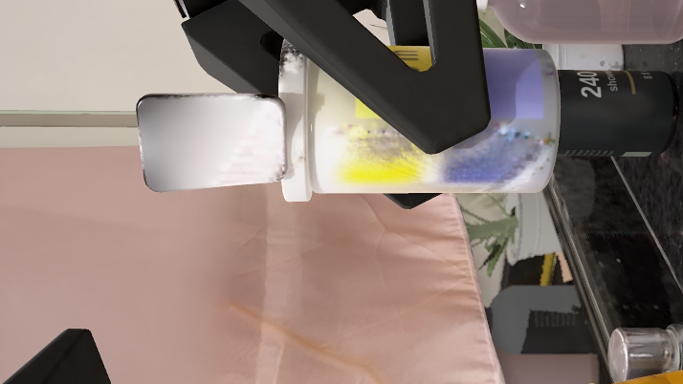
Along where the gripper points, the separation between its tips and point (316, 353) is twenty-three centimetres.
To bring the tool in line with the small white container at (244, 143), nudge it left.
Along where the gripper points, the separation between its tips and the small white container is six centimetres.
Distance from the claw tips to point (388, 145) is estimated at six centimetres.
